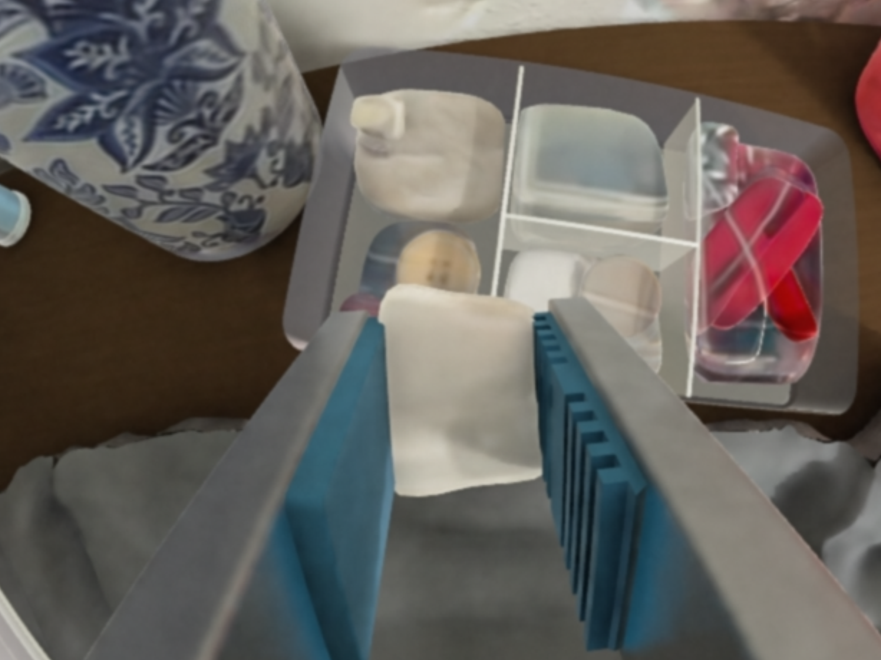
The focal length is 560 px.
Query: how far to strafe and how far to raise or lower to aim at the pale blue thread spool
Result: 0.178 m left, 0.021 m up
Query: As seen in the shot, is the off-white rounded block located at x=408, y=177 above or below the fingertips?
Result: above
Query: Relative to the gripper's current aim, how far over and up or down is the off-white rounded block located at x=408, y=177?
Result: 0.015 m left, 0.026 m up
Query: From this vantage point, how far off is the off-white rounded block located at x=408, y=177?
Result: 0.163 m
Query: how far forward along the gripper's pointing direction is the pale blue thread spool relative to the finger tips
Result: 0.096 m
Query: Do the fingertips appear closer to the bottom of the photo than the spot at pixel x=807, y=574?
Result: no
